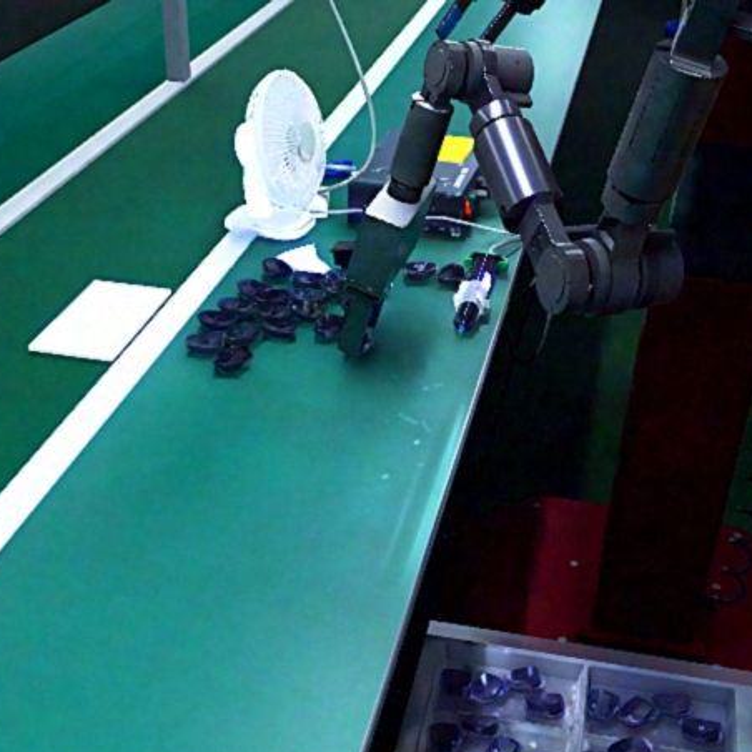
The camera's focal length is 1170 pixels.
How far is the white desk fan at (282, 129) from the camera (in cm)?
147.8
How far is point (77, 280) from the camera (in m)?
1.488
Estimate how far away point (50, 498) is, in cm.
109.2
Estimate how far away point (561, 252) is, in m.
1.033
